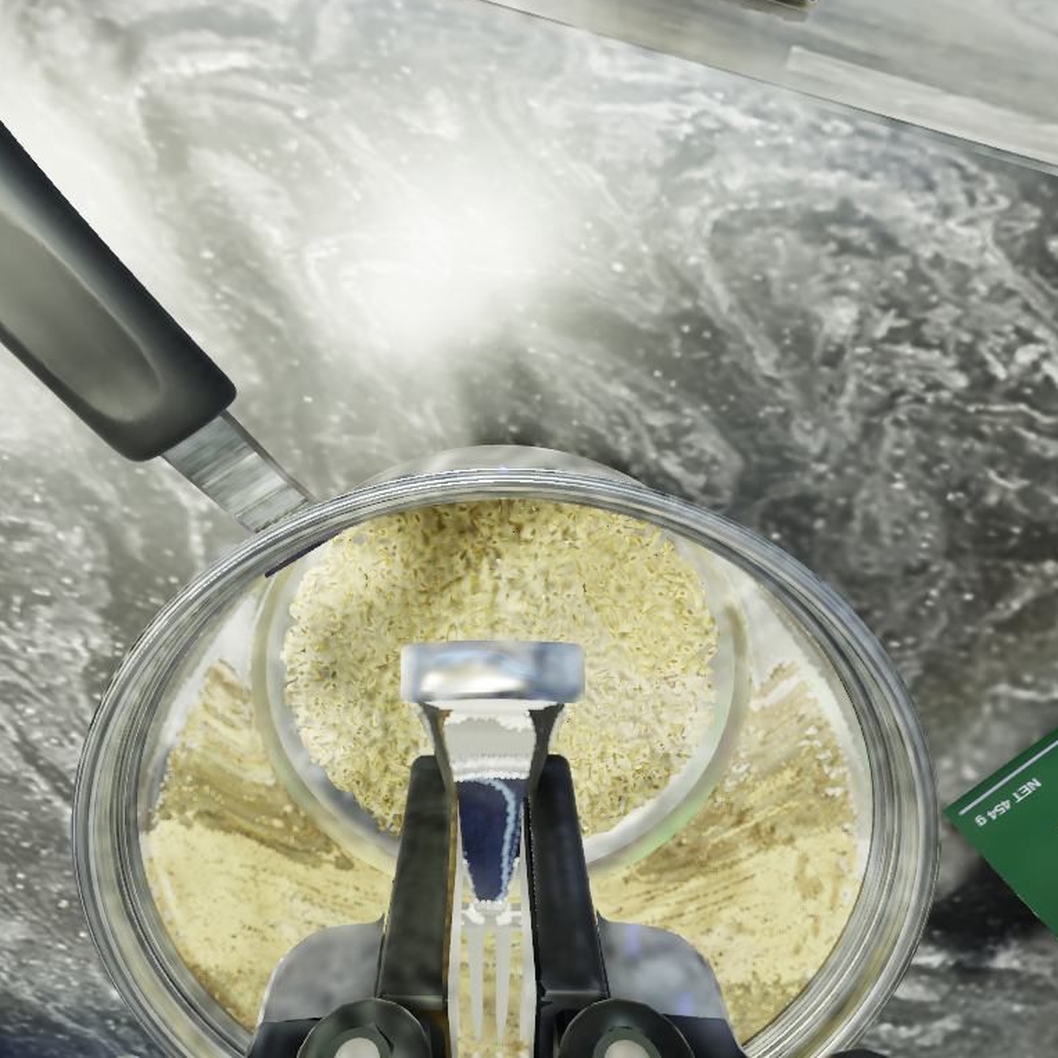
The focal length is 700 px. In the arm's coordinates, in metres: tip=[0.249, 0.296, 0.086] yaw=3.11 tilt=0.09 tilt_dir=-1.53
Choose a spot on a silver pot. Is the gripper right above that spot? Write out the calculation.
Silver pot: pixel (218, 759)
Going straight down, the gripper lands at: (491, 558)
Error right in the picture ≈ -0.076 m
Error up in the picture ≈ -0.046 m
Picture right, in the arm's axes = (cos(yaw), sin(yaw)) = (cos(3.11), sin(3.11)) = (-1.000, 0.032)
Picture up, in the arm's axes = (-sin(yaw), cos(yaw)) = (-0.032, -1.000)
Move = error right · picture right + error up · picture up = -0.076 · (-1.000, 0.032) + (-0.046) · (-0.032, -1.000) = (0.077, 0.044) m
Goal = tip + move = (0.249, 0.296) + (0.077, 0.044) = (0.326, 0.340) m
Length of the move = √(0.077² + 0.044²) = 0.089 m
Lined up (within 0.02 m)? 0.089 ≥ 0.02, so no
